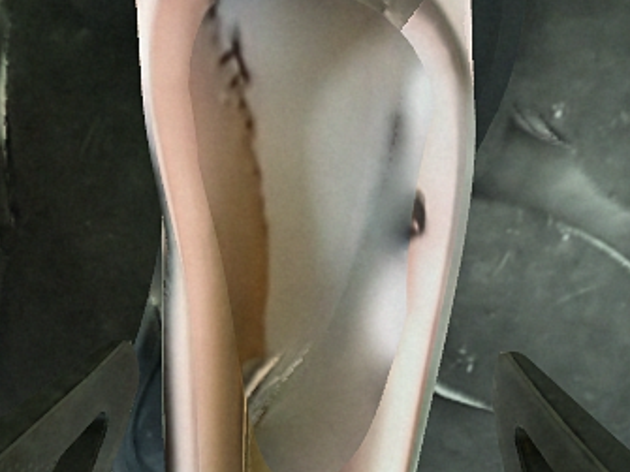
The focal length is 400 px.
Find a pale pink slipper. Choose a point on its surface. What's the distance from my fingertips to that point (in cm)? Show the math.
Where the fingertips would meet: at (314, 361), depth ≈ 9.8 cm
Pale pink slipper: at (296, 83), depth ≈ 11.5 cm
Ahead = object depth - fingertip depth = 11.5 - 9.8 = 1.7 cm
Right of the fingertips ≈ -0.6 cm
Down from the fingertips ≈ -7.3 cm
Straight-line distance = sqrt(ahead^2 + right^2 + down^2) = sqrt(1.7^2 + (-0.6)^2 + (-7.3)^2) = 7.5 cm
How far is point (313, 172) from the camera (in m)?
0.120
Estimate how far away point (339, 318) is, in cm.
12.7
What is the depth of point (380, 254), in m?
0.124
